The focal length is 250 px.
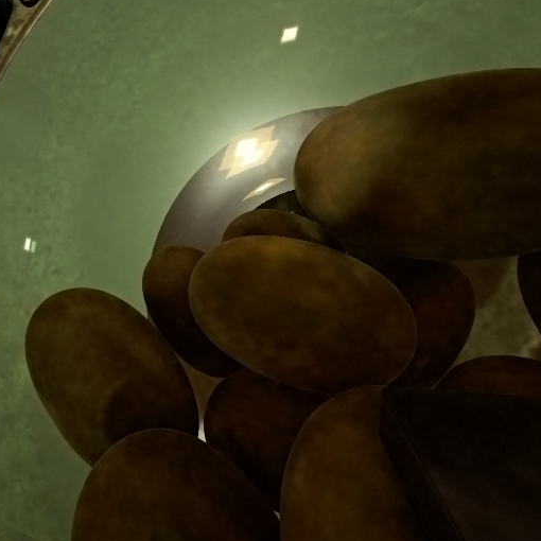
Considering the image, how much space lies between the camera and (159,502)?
2.01 inches

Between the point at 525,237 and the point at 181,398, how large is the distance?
0.122 meters

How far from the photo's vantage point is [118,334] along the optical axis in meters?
0.088

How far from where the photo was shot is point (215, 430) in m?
0.095

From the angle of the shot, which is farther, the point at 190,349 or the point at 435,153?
the point at 190,349

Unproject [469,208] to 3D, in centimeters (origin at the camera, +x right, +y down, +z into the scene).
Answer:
(5.2, -1.6, 7.6)

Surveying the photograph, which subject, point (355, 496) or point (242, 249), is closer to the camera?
point (355, 496)

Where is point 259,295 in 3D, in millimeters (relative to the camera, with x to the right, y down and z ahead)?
(-4, 8, 73)

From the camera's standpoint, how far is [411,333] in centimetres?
7.6

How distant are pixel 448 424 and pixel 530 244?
0.074 meters

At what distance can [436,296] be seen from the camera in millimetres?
106

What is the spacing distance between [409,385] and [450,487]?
0.295ft

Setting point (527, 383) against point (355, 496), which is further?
point (527, 383)

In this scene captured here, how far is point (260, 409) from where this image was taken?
0.310ft

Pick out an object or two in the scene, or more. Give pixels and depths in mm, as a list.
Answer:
- long potato (434,169): 77 mm
- black cord (34,2): 240 mm

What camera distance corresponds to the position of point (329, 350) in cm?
6.9

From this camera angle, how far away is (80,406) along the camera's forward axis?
0.244 ft

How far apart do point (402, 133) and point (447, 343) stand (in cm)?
7.6
